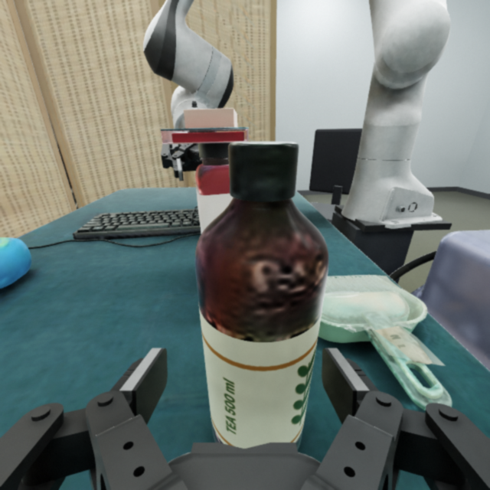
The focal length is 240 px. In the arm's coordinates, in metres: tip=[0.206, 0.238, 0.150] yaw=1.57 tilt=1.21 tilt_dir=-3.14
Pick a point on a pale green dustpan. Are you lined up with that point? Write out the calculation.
Pale green dustpan: at (361, 305)
Going straight down, the gripper lands at: (245, 439)
Error right in the picture ≈ 0.123 m
Error up in the picture ≈ 0.107 m
Picture right, in the arm's axes = (cos(yaw), sin(yaw)) = (cos(1.57), sin(1.57)) = (0.001, 1.000)
Picture up, in the arm's axes = (-sin(yaw), cos(yaw)) = (-1.000, 0.001)
Move = error right * picture right + error up * picture up = 0.123 * (0.001, 1.000) + 0.107 * (-1.000, 0.001) = (-0.107, 0.123) m
New position = tip + move = (0.206, 0.238) + (-0.107, 0.123) = (0.099, 0.361) m
Length of the move = sqrt((-0.107)^2 + 0.123^2) = 0.163 m
Lined up (within 0.02 m)? 0.163 >= 0.02, so no
